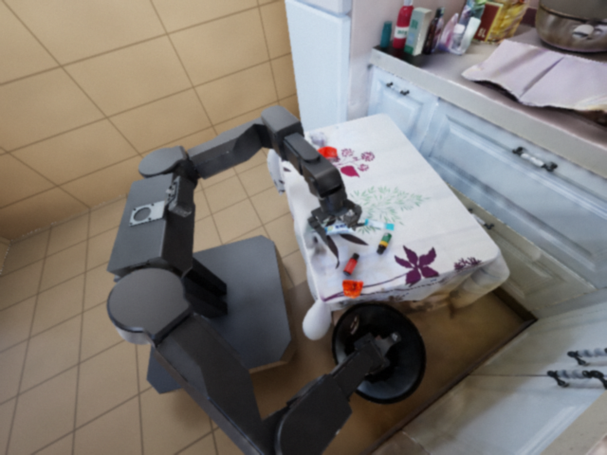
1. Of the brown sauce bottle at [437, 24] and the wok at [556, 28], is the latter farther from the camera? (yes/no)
no
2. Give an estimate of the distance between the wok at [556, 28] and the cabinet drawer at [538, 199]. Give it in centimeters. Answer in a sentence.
I'd say 52.3 cm.
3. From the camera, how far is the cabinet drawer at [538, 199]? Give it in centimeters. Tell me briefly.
About 78.2 cm from the camera.
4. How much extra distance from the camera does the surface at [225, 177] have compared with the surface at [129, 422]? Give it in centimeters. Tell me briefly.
By about 83.8 cm.
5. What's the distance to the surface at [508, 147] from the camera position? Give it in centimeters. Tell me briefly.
78.4 cm or so.
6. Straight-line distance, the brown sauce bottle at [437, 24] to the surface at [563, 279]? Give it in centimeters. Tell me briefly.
approx 108.6 cm
